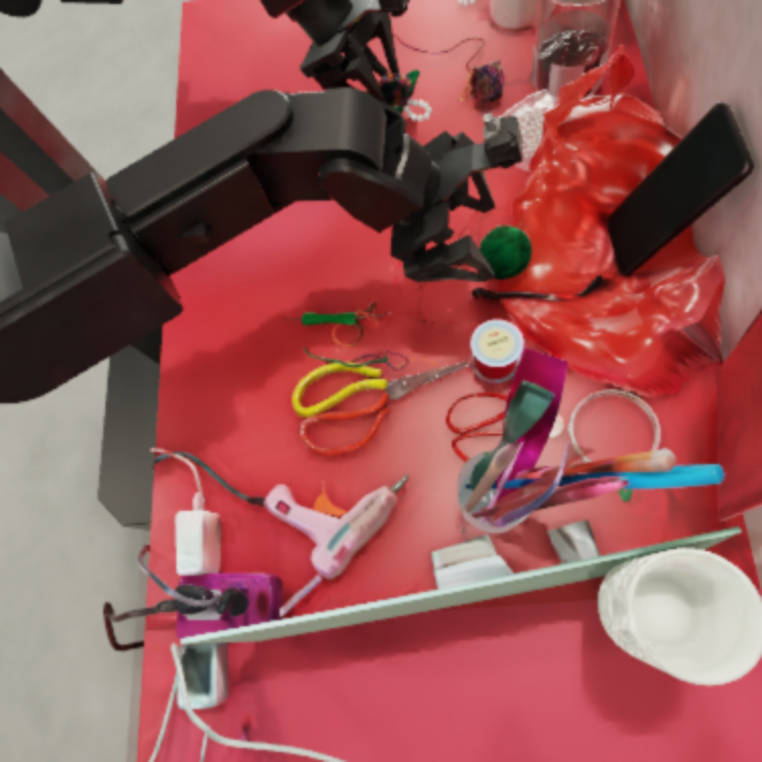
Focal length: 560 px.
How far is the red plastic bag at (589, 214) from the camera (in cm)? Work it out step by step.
True size ≈ 31.5 cm
Opposite edges: (555, 104), (646, 396)
Size in the image = √((646 − 555)² + (396 − 104)²) = 306 px
Depth = focal length × true size ÷ size in the image = 560 × 31.5 ÷ 306 = 57.6 cm
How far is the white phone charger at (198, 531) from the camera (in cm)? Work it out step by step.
True size ≈ 8.3 cm
Opposite edges: (198, 492), (198, 575)
Size in the image = 575 − 492 = 83 px
Depth = focal length × true size ÷ size in the image = 560 × 8.3 ÷ 83 = 56.0 cm
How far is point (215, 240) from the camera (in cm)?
46.1
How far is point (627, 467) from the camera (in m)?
0.361
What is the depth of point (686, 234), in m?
0.593
